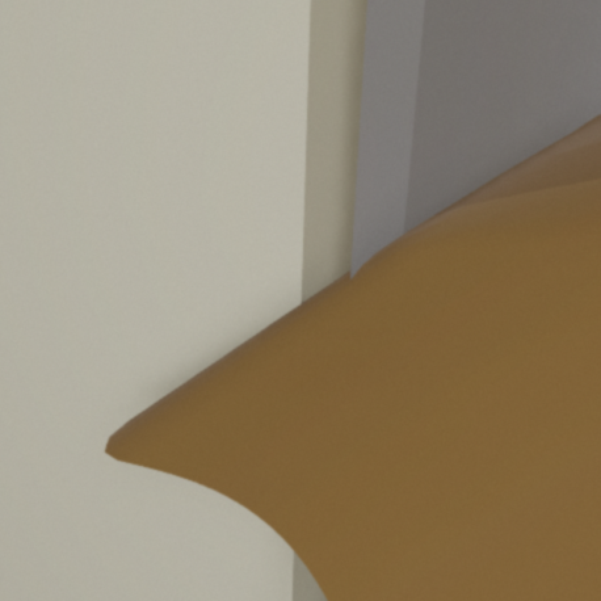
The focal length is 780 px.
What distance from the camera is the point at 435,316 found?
0.11 metres

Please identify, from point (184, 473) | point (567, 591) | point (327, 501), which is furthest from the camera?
point (184, 473)

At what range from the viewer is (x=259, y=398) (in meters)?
0.12

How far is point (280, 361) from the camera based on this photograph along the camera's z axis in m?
0.13

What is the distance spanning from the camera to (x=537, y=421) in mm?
92

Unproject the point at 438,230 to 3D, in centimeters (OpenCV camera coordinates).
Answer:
(2.3, -1.2, 13.3)

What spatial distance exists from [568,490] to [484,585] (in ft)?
0.04

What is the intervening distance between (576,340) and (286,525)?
0.04 metres

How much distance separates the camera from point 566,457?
0.09m

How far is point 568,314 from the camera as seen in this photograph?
3.96 inches

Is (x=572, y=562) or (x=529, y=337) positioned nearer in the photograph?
(x=572, y=562)

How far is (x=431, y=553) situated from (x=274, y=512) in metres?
0.03

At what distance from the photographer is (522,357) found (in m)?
0.10

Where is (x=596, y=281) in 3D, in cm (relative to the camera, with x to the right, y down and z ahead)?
(3.8, -0.2, 10.2)

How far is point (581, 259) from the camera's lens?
10.6 cm

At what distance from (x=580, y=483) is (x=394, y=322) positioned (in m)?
0.04

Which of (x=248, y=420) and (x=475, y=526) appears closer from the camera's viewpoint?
(x=475, y=526)

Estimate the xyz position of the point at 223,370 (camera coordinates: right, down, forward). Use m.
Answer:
(-0.013, 0.012, 0.135)

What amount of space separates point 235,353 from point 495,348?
0.170 feet

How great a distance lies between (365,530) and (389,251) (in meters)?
0.06

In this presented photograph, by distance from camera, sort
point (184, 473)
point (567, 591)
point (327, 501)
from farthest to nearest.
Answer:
point (184, 473)
point (327, 501)
point (567, 591)

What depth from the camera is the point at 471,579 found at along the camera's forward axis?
8.3cm

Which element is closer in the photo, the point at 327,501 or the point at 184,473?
the point at 327,501
